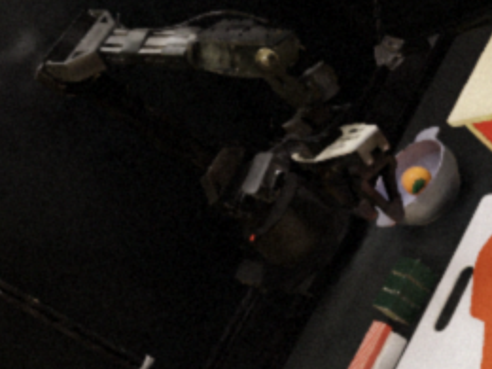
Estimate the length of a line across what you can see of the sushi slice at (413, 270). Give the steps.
True size ≈ 4.9 cm
Edge pixels: (397, 261), (434, 282)
Apparent size = sqrt((434 - 397)^2 + (282 - 261)^2) = 43 px
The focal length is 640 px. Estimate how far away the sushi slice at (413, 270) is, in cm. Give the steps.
Depth = focal length * true size / apparent size = 640 * 4.9 / 43 = 72.9 cm
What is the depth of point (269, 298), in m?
1.046
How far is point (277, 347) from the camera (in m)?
0.901
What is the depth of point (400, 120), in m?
1.015
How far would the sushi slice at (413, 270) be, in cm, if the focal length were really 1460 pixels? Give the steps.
Depth = focal length * true size / apparent size = 1460 * 4.9 / 43 = 166.4 cm
